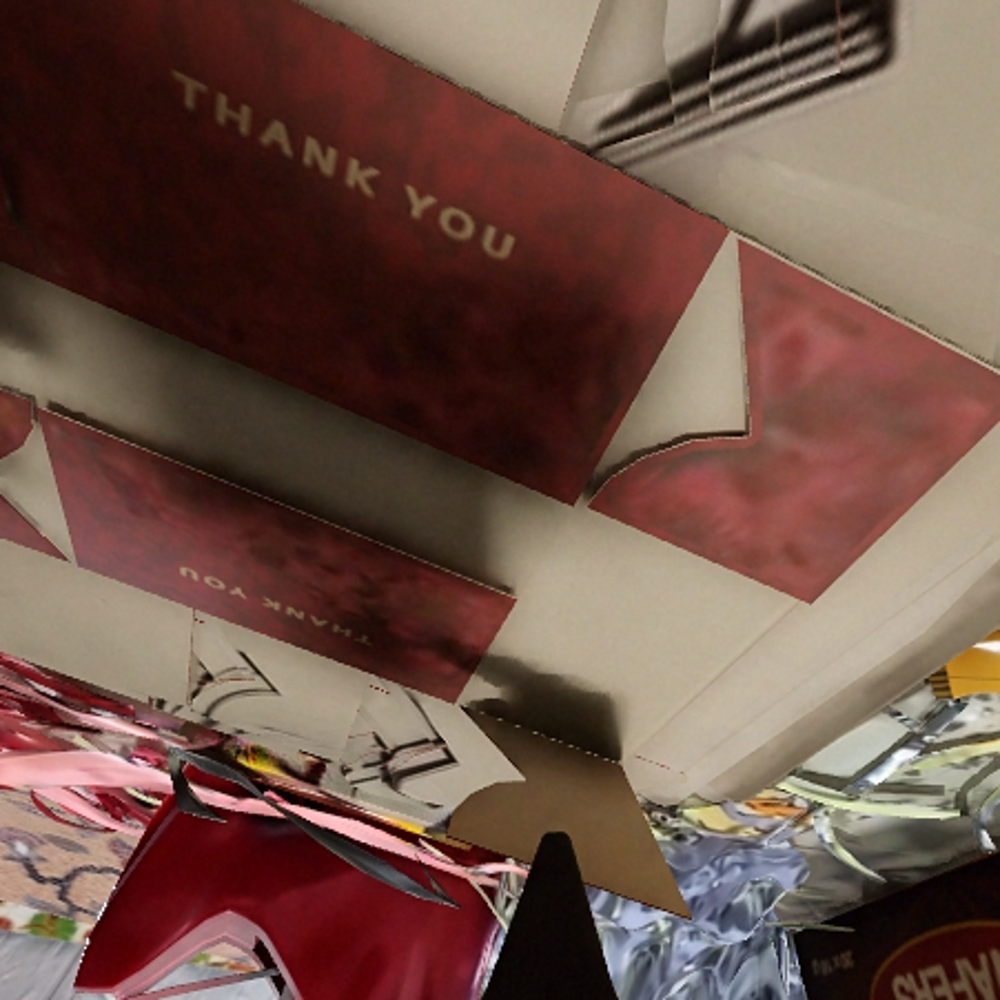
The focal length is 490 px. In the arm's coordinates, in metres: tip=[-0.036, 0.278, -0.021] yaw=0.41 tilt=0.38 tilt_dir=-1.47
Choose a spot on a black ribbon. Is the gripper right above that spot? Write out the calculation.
Black ribbon: at (335, 845)
Where the gripper would land: (585, 597)
Gap right in the picture ≈ -0.094 m
Gap up in the picture ≈ -0.119 m
Picture right, in the arm's axes = (cos(yaw), sin(yaw)) = (cos(0.41), sin(0.41)) = (0.917, 0.399)
Picture up, in the arm's axes = (-sin(yaw), cos(yaw)) = (-0.399, 0.917)
Move = gap right · picture right + gap up · picture up = -0.094 · (0.917, 0.399) + (-0.119) · (-0.399, 0.917) = (-0.039, -0.147) m
Target = tip + move = (-0.036, 0.278) + (-0.039, -0.147) = (-0.075, 0.131) m
Distance to move = √((-0.039)² + (-0.147)²) = 0.152 m
Lined up (within 0.02 m)? 0.152 ≥ 0.02, so no
